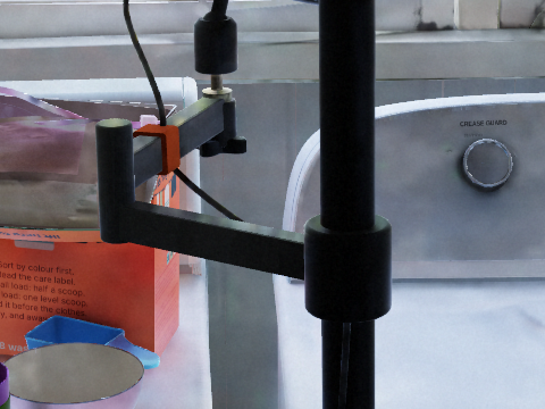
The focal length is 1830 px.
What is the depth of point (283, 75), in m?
2.100
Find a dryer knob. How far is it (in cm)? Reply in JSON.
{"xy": [477, 161], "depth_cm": 185.9}
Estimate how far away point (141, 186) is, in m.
1.586
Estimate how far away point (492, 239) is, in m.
1.864
